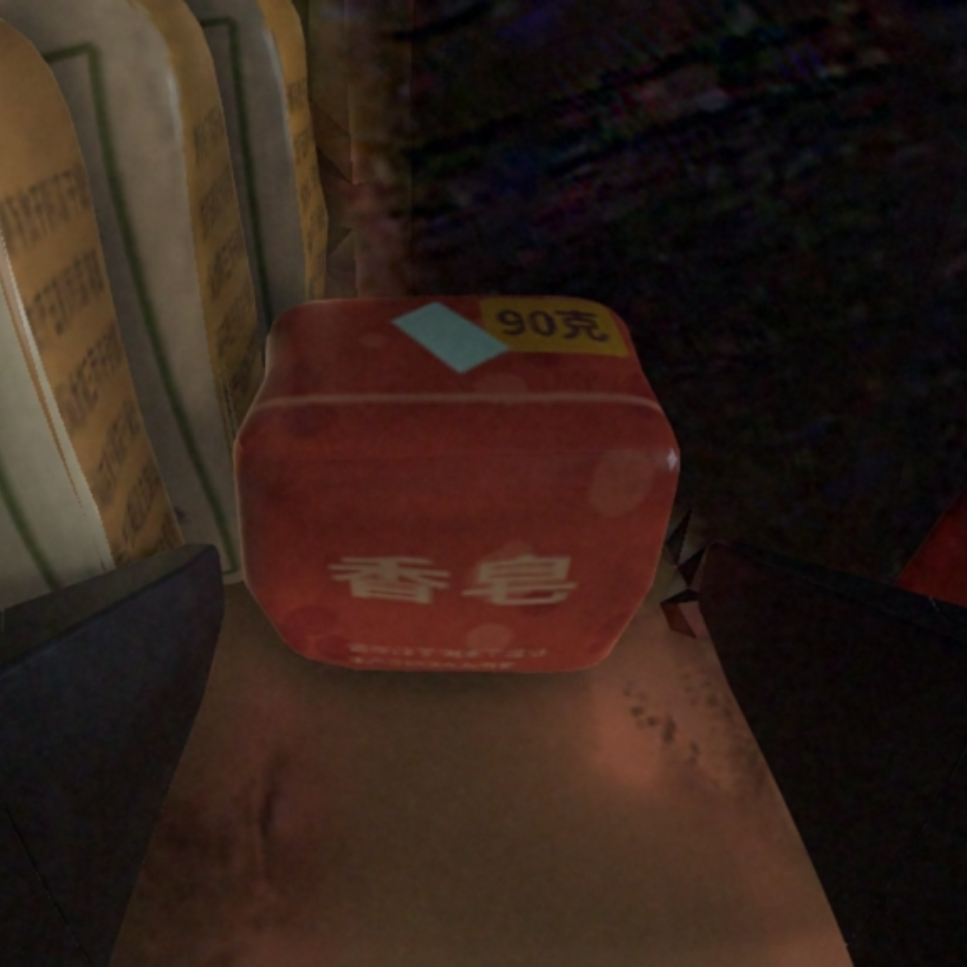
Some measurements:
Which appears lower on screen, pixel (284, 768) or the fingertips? pixel (284, 768)
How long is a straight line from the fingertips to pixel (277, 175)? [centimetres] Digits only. 8
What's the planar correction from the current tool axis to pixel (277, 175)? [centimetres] 3 to the left, 6 up
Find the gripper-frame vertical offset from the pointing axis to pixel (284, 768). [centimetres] 4 down
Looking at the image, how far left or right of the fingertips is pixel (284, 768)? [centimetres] 3 to the left
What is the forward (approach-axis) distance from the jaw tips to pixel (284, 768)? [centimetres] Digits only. 1
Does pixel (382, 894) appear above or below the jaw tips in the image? below
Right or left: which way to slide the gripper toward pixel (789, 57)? right
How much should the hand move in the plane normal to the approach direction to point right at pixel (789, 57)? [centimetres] 5 to the right, 8 up
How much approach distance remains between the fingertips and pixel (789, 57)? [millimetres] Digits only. 17
